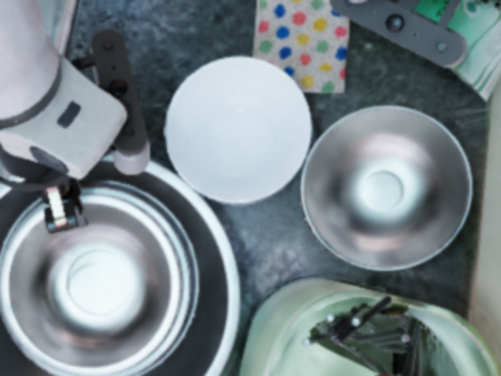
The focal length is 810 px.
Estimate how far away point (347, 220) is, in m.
0.803
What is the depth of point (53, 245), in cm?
84.0
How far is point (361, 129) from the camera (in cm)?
78.5
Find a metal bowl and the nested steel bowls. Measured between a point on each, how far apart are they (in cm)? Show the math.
Metal bowl: pixel (164, 347), depth: about 77.7 cm
Nested steel bowls: pixel (71, 287), depth: about 84.5 cm
Offset in the image plane: about 10.9 cm
Depth offset = 84.5 - 77.7 = 6.8 cm
Straight-line distance = sqrt(offset in the image plane^2 + depth offset^2) = sqrt(10.9^2 + 6.8^2) = 12.8 cm
